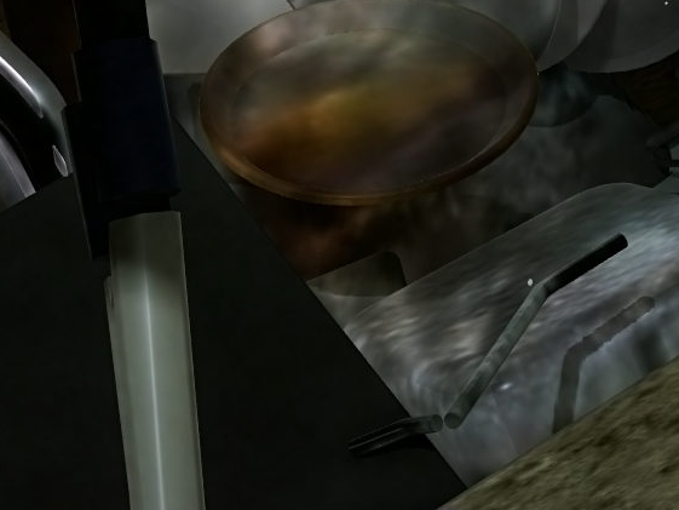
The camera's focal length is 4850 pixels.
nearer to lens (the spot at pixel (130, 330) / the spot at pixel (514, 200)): The spot at pixel (130, 330).
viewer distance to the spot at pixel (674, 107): 206 centimetres.
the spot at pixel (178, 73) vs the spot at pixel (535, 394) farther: The spot at pixel (178, 73).
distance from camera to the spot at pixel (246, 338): 140 centimetres.
